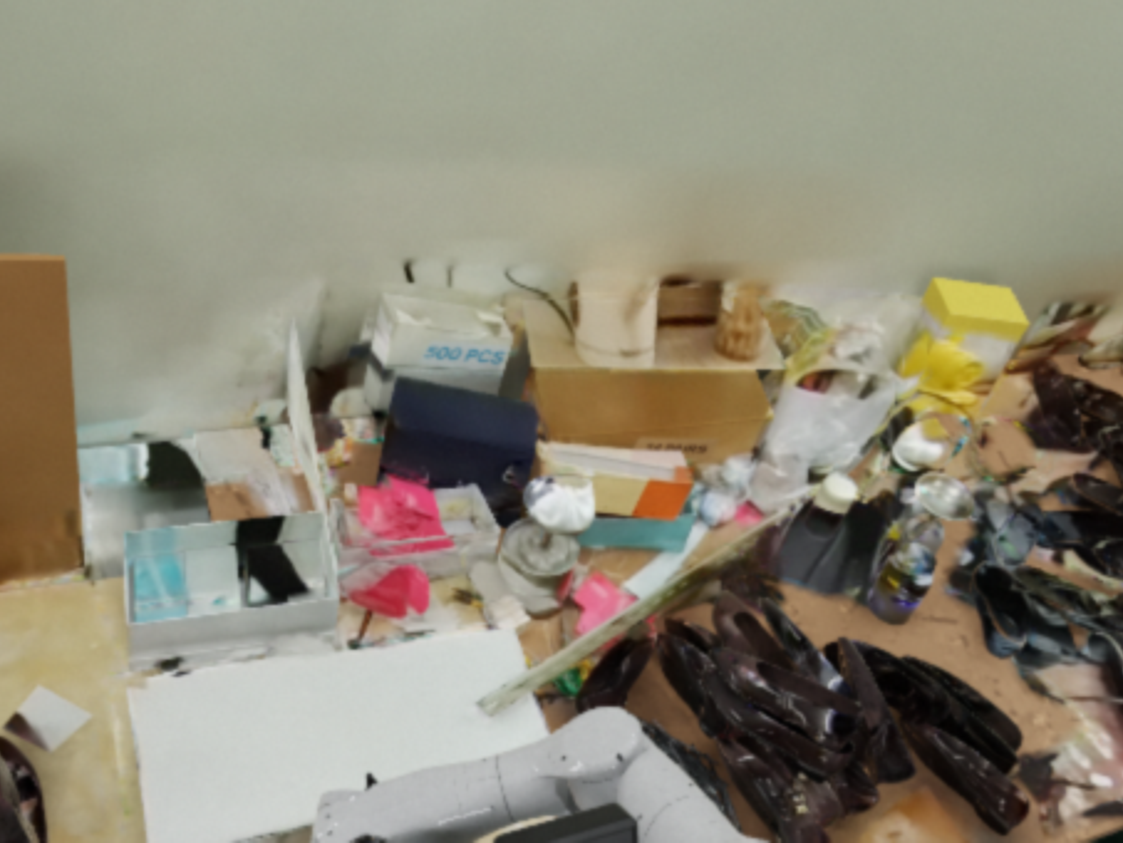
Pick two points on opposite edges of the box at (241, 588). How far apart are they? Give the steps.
Real size: about 31.7 cm
Edge pixels: (126, 602), (336, 578)
Apparent size = sqrt((336 - 126)^2 + (602 - 578)^2) = 211 px
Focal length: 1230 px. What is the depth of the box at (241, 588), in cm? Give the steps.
Depth = focal length * real size / apparent size = 1230 * 31.7 / 211 = 184.8 cm
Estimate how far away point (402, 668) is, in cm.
188.5
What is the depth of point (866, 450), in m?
2.58
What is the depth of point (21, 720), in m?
1.73
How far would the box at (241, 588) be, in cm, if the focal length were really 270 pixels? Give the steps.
Depth = focal length * real size / apparent size = 270 * 31.7 / 211 = 40.6 cm
